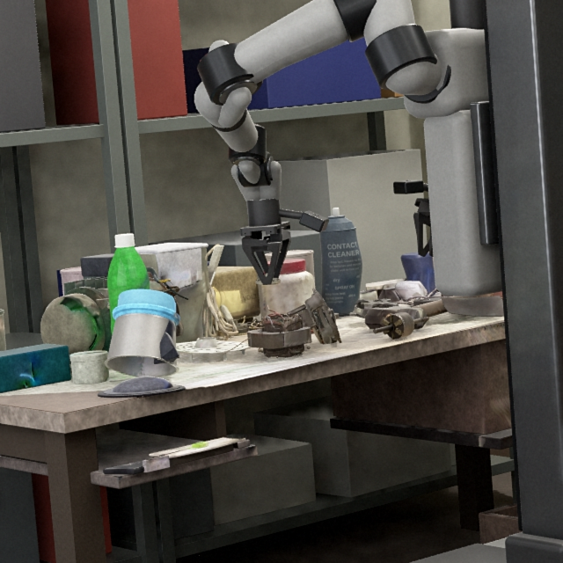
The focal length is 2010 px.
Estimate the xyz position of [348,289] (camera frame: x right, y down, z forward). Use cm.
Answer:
(12.7, 1.6, 377.6)

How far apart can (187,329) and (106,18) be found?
26.71 inches

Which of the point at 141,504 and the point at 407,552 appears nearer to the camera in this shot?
the point at 141,504

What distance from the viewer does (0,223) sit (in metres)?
4.167

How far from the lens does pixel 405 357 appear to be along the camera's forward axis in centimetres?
336.1

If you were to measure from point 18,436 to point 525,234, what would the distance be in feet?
2.723

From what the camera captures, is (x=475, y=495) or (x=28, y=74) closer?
(x=28, y=74)

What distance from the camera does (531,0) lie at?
296.5 centimetres

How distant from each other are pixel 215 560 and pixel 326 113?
0.982 meters

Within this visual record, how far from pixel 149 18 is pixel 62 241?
0.565m

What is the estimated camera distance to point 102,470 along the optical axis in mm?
2980

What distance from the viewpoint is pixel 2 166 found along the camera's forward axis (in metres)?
4.136

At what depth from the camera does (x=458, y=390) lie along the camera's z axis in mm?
3553

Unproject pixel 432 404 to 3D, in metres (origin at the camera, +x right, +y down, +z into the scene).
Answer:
(0.271, 0.221, 3.611)

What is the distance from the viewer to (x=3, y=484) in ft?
12.468

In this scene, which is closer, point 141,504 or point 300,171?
point 141,504

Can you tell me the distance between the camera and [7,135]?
3696 millimetres
